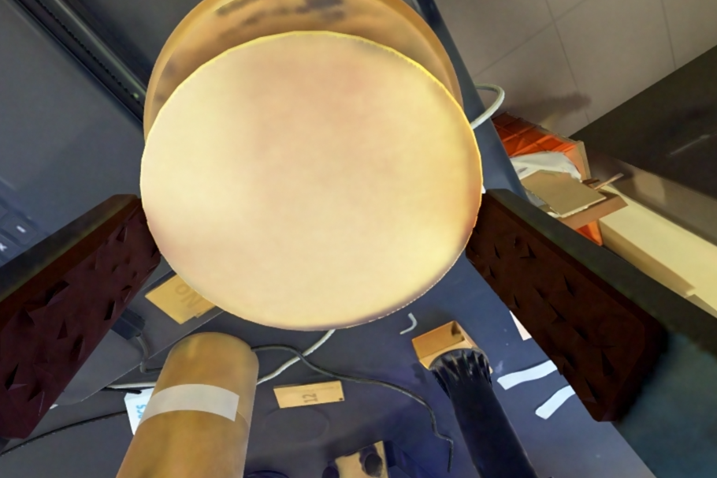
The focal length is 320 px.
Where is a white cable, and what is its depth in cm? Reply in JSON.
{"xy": [483, 115], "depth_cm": 19.5}
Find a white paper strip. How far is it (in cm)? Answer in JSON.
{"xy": [561, 393], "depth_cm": 35.5}
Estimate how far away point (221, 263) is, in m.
0.075
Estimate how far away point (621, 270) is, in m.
0.044
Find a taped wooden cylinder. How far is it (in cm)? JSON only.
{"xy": [209, 431], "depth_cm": 22.2}
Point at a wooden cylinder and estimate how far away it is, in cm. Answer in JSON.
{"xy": [346, 182], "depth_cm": 6.6}
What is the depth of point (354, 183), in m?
0.066
